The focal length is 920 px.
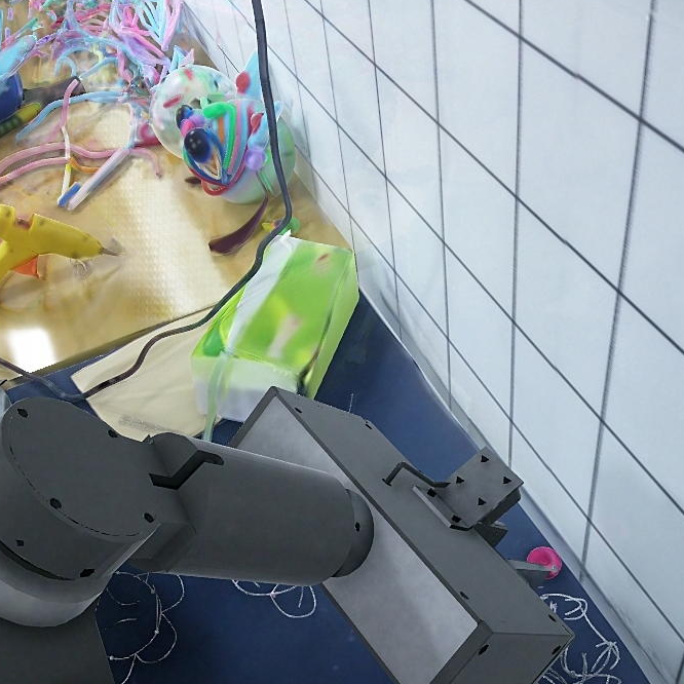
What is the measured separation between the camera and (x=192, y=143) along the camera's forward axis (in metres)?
0.93

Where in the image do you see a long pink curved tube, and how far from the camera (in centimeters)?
[21,154], 113.5 centimeters

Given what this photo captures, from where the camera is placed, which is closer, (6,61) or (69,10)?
(6,61)

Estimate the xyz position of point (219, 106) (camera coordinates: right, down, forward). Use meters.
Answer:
(-0.127, -0.243, 0.944)

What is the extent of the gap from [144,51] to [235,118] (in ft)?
1.09

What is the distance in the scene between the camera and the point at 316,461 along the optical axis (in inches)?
15.93

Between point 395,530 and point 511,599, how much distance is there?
6.0 centimetres

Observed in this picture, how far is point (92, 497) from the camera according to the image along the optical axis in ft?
0.88

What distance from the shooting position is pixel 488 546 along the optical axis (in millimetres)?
431

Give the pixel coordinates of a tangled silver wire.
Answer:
[585, 668]

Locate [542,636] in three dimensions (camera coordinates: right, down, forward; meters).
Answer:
(0.081, 0.119, 0.373)

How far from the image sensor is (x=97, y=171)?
3.531ft

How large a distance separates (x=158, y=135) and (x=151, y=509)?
0.83 m

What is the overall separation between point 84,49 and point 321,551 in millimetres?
1156

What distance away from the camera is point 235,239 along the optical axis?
95.0 cm

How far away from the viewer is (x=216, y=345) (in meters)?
0.74

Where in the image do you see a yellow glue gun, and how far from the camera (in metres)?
(52,234), 0.904 metres

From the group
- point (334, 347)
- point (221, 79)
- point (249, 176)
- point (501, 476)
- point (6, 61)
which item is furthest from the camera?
point (6, 61)

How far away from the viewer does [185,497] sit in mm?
301

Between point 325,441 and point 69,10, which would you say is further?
point 69,10
